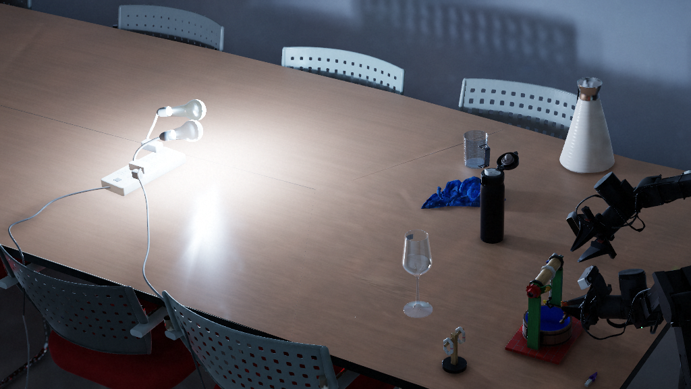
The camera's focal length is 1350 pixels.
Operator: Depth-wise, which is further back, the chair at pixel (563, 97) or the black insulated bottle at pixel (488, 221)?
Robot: The chair.
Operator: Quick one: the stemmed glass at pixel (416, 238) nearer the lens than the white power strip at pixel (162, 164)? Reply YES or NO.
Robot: YES.
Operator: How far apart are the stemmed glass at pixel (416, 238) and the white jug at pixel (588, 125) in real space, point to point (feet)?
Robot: 2.9 feet.
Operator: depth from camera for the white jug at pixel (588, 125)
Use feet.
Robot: 13.2 feet.
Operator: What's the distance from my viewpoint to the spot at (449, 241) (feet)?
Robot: 12.4 feet.
